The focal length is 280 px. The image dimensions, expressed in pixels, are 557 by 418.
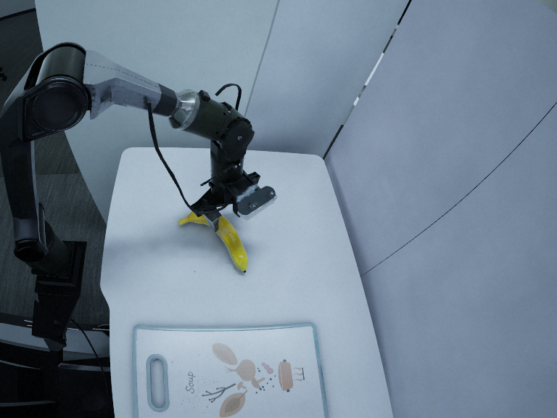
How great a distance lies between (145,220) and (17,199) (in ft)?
1.073

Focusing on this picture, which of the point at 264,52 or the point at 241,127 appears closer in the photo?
the point at 241,127

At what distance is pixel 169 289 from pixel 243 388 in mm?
243

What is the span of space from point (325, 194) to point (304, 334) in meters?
0.382

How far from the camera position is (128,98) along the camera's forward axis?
254 millimetres

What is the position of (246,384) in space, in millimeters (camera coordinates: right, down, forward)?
(-58, 325, 439)

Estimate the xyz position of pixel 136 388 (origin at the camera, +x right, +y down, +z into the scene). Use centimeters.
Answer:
(-25.5, 32.3, 37.8)

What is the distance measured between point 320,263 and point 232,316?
0.239 meters

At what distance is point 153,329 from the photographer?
1.473 ft

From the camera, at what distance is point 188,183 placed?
662 millimetres

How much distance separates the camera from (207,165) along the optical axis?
70.7 cm

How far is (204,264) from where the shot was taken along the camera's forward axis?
1.842 ft

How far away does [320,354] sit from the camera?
20.16 inches

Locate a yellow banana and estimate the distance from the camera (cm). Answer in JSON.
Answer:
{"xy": [234, 242], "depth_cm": 57.0}

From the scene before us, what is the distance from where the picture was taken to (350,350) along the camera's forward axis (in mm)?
529

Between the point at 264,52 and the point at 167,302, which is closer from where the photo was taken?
the point at 167,302

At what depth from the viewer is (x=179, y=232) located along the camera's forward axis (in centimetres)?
58.5
